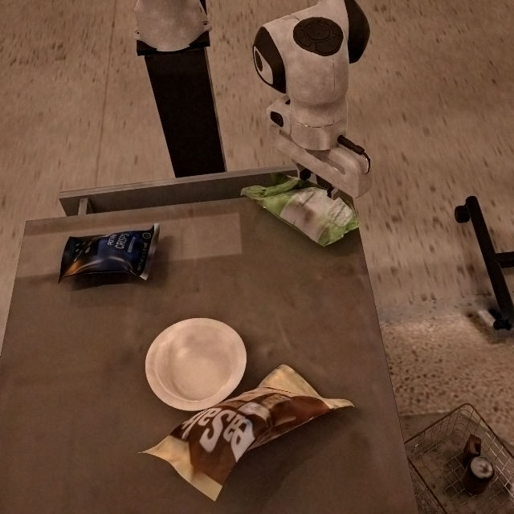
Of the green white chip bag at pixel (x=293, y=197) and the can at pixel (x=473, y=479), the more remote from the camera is the can.
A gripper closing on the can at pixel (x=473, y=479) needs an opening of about 6.7 cm.
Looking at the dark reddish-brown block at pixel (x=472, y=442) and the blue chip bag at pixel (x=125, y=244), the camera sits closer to the blue chip bag.
